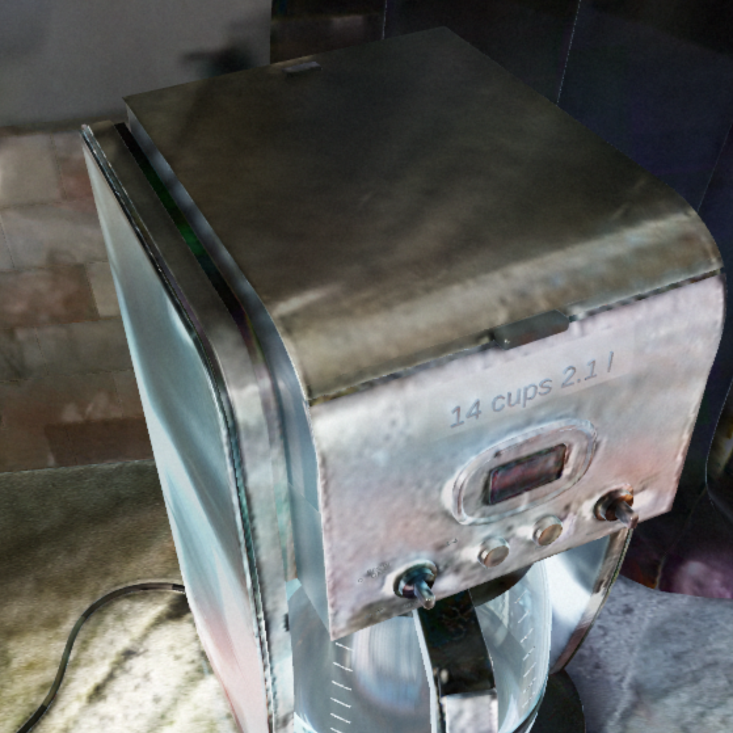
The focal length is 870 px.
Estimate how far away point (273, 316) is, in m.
0.264
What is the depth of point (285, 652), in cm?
37.5
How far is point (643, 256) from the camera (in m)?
0.286
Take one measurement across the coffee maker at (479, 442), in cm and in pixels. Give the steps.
Physical span ≈ 25.4 cm
Endpoints: (168, 515), (703, 390)
Span in pixels = sqrt((703 - 168)^2 + (515 - 390)^2) = 549 px
